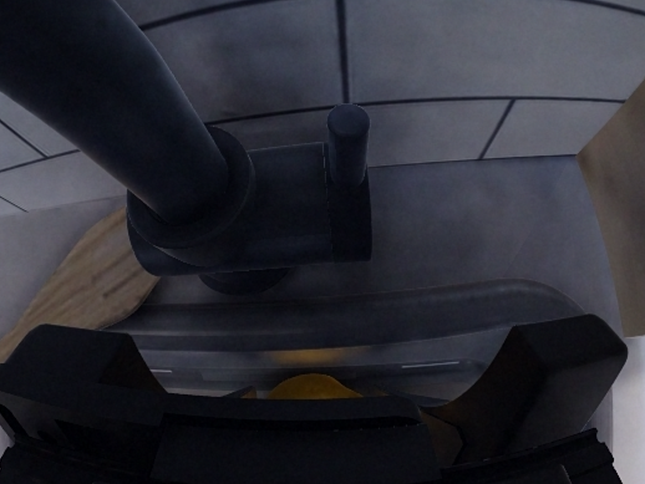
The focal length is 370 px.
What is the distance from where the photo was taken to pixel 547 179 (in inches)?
4.73

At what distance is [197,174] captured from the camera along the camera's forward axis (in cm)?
6.6

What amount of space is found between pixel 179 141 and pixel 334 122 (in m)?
0.03

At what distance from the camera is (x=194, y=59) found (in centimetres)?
7.0

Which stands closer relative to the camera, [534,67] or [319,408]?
[319,408]

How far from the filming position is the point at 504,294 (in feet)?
0.34

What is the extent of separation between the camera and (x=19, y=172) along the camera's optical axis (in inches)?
4.00

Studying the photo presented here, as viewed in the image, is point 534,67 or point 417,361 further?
point 417,361

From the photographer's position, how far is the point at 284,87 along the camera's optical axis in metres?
0.08

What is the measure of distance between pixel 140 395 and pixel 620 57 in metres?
0.12

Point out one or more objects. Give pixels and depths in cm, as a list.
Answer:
- faucet handle (350, 227): 8.4 cm

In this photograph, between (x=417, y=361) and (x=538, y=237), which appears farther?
(x=417, y=361)

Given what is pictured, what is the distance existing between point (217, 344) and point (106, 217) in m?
0.07

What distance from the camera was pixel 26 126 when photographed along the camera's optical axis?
79mm

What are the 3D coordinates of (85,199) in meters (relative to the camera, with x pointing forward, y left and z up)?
(0.130, 0.096, 0.016)

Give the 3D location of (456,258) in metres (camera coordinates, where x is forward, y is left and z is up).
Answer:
(0.115, -0.043, -0.006)

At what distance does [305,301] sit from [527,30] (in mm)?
95

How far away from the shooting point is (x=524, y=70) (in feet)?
0.26
